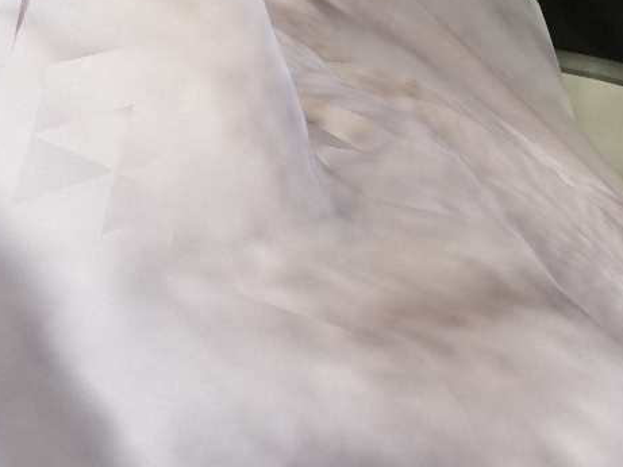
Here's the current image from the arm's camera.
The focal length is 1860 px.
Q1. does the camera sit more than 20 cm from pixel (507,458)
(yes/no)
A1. no

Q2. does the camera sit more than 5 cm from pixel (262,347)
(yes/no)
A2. yes

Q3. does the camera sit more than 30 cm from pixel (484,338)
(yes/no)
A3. no

